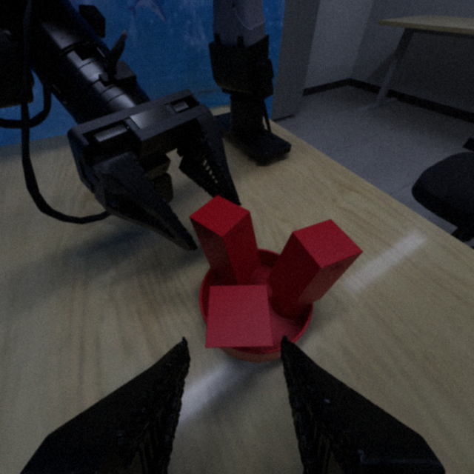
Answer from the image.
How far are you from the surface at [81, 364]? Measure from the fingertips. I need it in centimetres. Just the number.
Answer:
15.0
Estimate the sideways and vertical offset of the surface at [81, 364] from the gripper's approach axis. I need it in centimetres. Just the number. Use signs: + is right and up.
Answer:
(-13.2, -5.7)
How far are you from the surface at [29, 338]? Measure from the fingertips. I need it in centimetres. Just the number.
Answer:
20.5
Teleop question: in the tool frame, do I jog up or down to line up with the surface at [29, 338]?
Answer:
down
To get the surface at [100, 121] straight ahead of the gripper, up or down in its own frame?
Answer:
up
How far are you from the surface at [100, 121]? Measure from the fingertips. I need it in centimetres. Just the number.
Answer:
16.3
